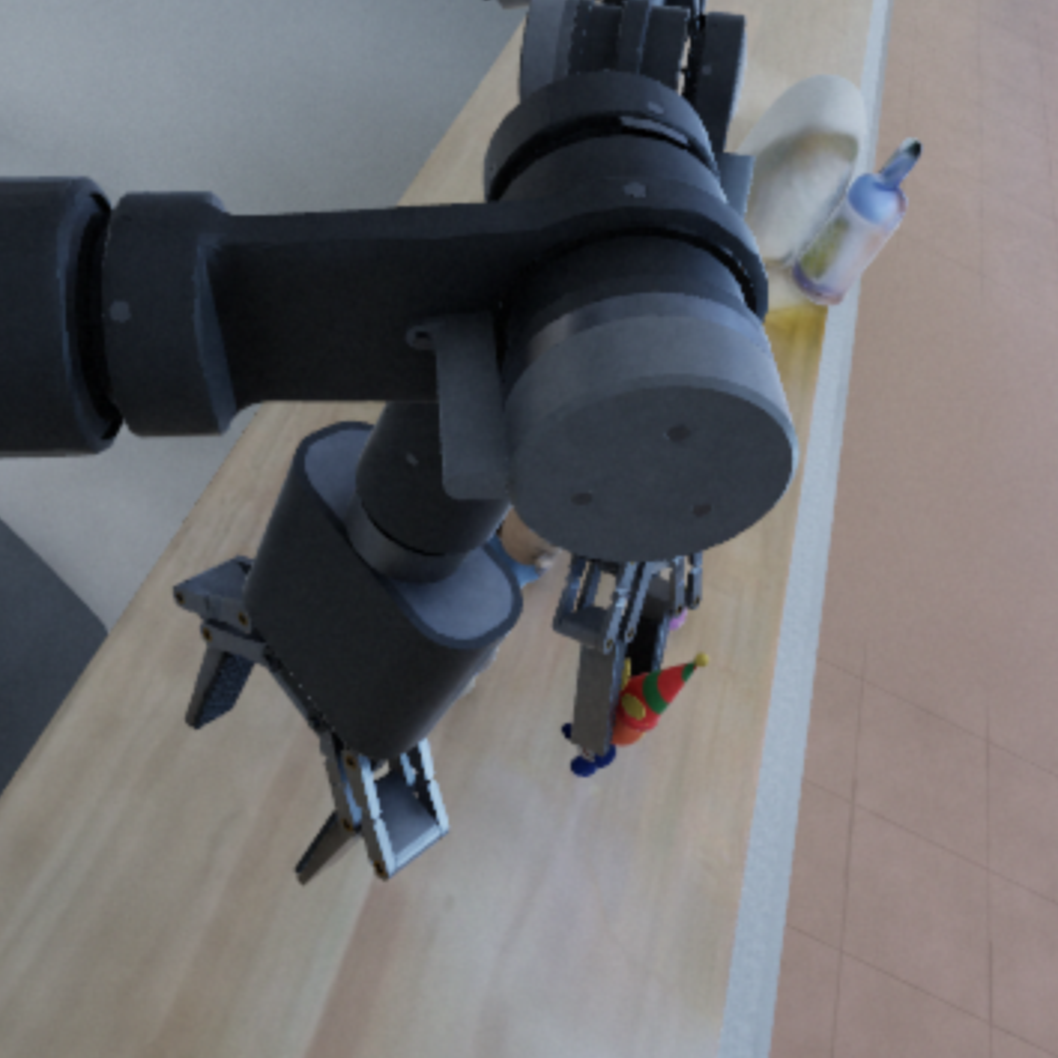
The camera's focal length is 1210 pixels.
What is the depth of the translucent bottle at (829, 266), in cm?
117.1
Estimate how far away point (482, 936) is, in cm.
64.3
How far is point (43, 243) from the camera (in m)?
0.23
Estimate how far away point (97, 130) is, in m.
2.10
